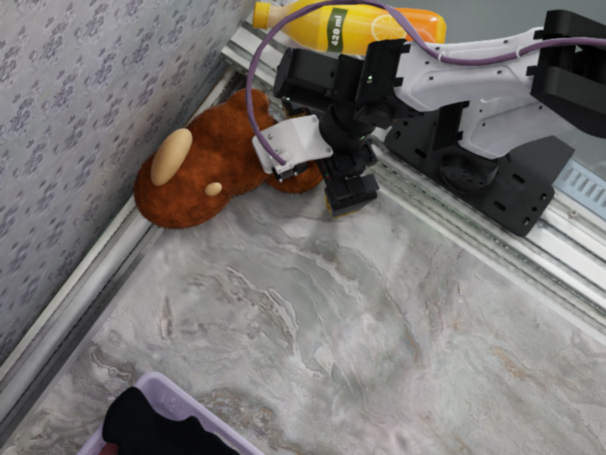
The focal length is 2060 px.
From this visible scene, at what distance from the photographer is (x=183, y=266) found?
2.374 meters

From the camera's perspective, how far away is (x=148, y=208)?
2.334 metres

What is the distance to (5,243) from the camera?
6.963 feet

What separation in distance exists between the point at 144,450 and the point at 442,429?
34.4 cm

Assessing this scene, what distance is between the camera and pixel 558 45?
2.015 metres

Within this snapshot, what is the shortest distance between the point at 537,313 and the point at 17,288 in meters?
0.593

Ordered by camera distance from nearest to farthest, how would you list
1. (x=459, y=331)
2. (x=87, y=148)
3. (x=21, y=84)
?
1. (x=21, y=84)
2. (x=87, y=148)
3. (x=459, y=331)

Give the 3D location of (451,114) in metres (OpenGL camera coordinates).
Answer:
(0.163, 0.123, -2.263)

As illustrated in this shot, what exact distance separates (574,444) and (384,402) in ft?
0.718

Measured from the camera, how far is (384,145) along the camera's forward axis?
2435mm

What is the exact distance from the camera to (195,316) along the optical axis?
7.734 ft

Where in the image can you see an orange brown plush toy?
[224,158]

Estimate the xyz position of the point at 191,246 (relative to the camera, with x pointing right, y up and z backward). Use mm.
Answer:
(-129, -21, -2381)

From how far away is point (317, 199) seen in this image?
7.881ft

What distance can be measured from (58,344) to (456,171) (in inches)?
19.99

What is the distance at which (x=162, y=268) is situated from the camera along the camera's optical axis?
2.372 meters

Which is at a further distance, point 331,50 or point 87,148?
point 331,50
